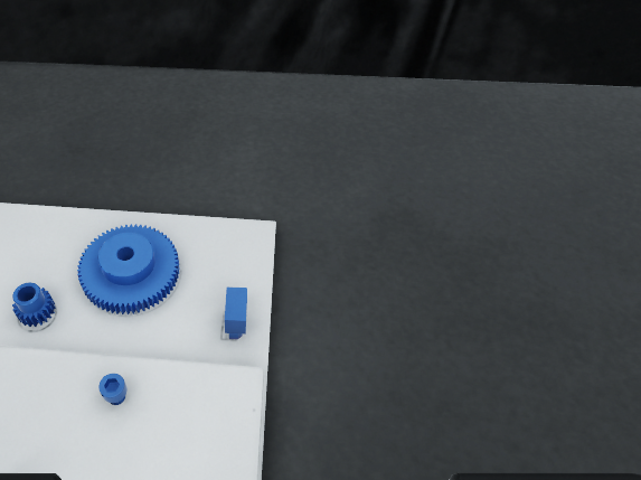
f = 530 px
**Question:** Which sits in front relative to the camera, the spot at [280, 190] or the large blue gear near [134, 257]? Use a full sentence.
**Answer:** Of the spot at [280, 190] and the large blue gear near [134, 257], the lower depth value goes to the large blue gear near [134, 257].

**Question:** Which is the closer of the two, the spot at [253, 479] or the spot at [421, 101]? Use a full sentence.
**Answer:** Between the spot at [253, 479] and the spot at [421, 101], the one closer to the camera is the spot at [253, 479].

**Question:** What depth does the camera see the spot at [290, 147] at? Use a full sentence.
**Answer:** Looking through the camera, the spot at [290, 147] is about 419 millimetres away.

**Question:** Find the distance between the large blue gear near [134, 257] and the small blue gear near [34, 311]. Use a full sentence.
**Answer:** The actual distance between the large blue gear near [134, 257] and the small blue gear near [34, 311] is close to 65 millimetres.

**Question:** how far is it the spot at [253, 479] to the spot at [361, 97]
Use a full sentence.
**Answer:** In the real scene, the spot at [253, 479] and the spot at [361, 97] are separated by 323 millimetres, point to point.

